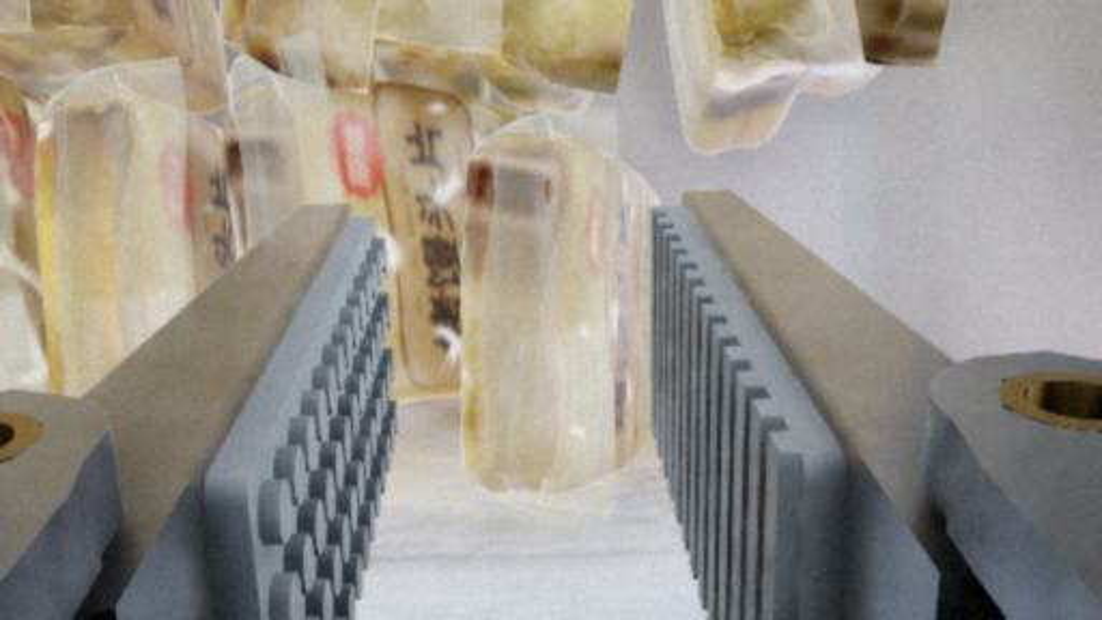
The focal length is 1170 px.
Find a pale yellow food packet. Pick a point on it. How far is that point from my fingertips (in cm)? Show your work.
Where the fingertips would meet: pixel (521, 332), depth: about 10.6 cm
Pale yellow food packet: pixel (556, 218), depth: about 16.4 cm
Ahead = object depth - fingertip depth = 16.4 - 10.6 = 5.8 cm
Right of the fingertips: about 0.3 cm
Down from the fingertips: about -1.5 cm
Distance = sqrt(ahead^2 + right^2 + down^2) = sqrt(5.8^2 + 0.3^2 + (-1.5)^2) = 6.0 cm
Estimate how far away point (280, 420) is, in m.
0.062
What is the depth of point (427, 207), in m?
0.191
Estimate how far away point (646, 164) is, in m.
0.236
